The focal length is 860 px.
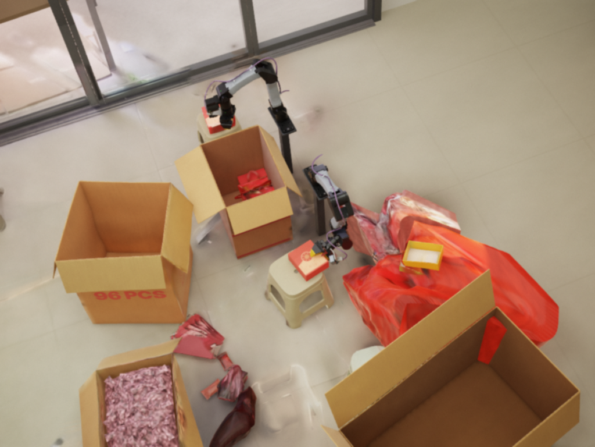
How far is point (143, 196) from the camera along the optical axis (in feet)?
14.111

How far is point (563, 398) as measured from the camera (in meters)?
3.810

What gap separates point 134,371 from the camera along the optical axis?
407.3cm

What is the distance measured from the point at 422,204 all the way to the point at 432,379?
0.844m

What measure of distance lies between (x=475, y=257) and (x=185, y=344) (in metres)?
1.543

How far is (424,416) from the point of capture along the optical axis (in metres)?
4.192

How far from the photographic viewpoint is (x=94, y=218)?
4.496m

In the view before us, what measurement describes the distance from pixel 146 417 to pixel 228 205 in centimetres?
145.2

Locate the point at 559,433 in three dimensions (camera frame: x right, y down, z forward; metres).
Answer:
(1.148, 0.916, 3.745)

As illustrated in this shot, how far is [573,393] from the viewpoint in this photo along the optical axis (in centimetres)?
369.9

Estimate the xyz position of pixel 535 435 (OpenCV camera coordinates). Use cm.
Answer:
(100.0, 88.7, 359.6)

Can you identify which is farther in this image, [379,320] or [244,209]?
[244,209]

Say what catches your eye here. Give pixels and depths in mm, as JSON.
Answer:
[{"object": "plastic stool", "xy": [290, 281], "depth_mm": 4315}, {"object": "dark red bag", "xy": [242, 418], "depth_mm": 4146}, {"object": "large carton", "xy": [523, 395], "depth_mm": 4165}, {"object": "open carton", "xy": [243, 219], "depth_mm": 4351}, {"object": "red gift box", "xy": [305, 269], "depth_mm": 4279}]

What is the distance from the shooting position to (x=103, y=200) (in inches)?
171.22

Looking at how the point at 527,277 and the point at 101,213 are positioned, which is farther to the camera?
the point at 101,213

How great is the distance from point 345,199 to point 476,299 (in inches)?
30.50

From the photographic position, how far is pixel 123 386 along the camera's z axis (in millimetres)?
4007
